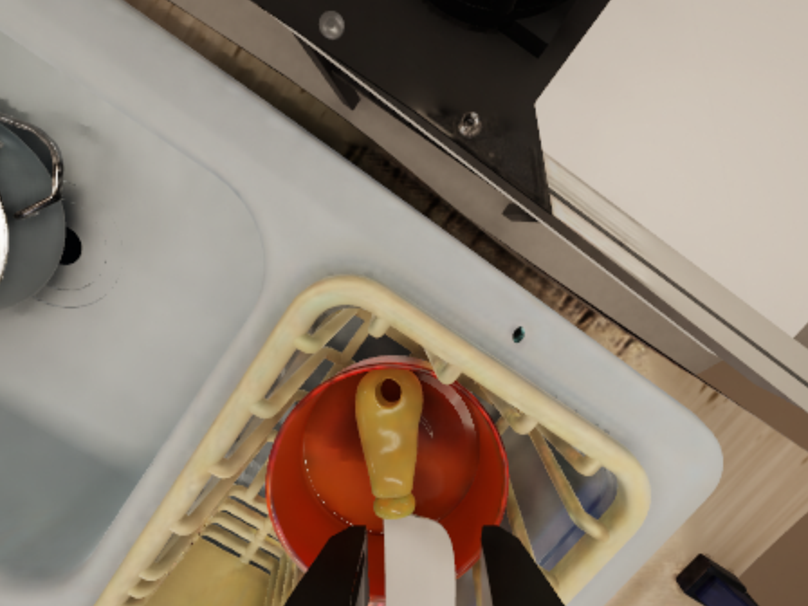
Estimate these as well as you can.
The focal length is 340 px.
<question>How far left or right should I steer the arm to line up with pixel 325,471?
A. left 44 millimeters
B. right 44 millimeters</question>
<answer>A</answer>
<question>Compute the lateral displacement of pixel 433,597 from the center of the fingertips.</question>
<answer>right 3 millimeters</answer>
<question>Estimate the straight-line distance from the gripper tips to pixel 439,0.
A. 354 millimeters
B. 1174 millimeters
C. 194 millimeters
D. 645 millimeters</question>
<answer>C</answer>
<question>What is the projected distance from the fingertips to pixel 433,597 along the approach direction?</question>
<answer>22 millimeters</answer>
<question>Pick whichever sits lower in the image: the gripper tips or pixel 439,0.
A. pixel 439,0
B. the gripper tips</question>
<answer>B</answer>
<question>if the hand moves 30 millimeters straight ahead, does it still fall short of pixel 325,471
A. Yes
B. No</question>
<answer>A</answer>
